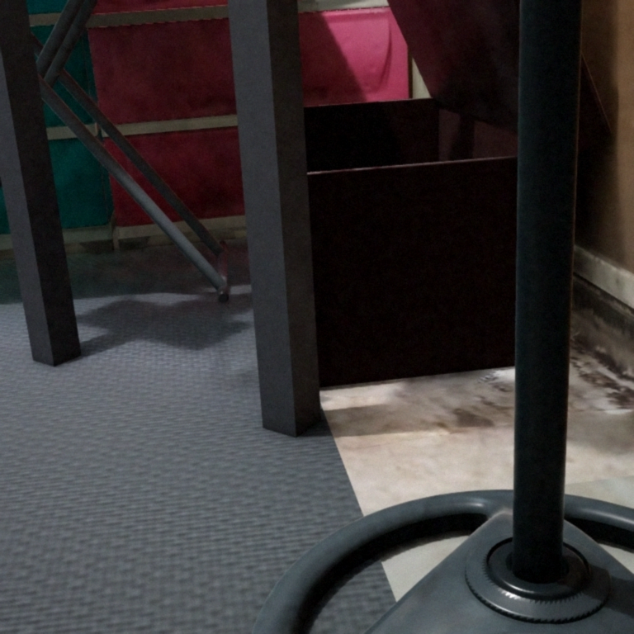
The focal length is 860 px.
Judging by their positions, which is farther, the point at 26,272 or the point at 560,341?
the point at 26,272

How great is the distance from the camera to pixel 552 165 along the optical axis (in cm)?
51.3

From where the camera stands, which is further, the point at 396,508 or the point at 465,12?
the point at 465,12

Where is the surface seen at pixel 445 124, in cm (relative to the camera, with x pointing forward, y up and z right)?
(162.4, 36.4, 24.2)

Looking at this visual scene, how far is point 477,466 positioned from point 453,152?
2.608 feet

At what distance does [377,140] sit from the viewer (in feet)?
5.447

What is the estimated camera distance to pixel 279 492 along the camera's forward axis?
92.2 centimetres

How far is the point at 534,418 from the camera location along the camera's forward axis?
0.572m

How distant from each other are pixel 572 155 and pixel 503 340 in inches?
27.38

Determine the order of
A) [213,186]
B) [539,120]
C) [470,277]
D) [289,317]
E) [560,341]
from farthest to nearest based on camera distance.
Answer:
[213,186], [470,277], [289,317], [560,341], [539,120]

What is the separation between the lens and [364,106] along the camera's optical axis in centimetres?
163.3

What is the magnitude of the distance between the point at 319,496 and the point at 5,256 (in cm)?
133.7

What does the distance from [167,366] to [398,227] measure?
0.417m

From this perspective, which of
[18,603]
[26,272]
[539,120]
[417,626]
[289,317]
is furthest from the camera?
[26,272]

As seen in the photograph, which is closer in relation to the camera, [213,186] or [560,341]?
[560,341]

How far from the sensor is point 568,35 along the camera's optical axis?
1.603ft

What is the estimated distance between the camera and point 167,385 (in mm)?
1214

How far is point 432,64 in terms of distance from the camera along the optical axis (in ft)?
4.991

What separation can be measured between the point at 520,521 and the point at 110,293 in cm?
119.0

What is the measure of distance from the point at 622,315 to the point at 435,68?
0.601 metres

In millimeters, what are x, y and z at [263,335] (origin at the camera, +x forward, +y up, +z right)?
(1018, -22, -63)

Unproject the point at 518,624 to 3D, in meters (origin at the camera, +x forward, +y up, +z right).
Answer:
(0.587, -0.210, 0.137)

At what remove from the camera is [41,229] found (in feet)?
4.079
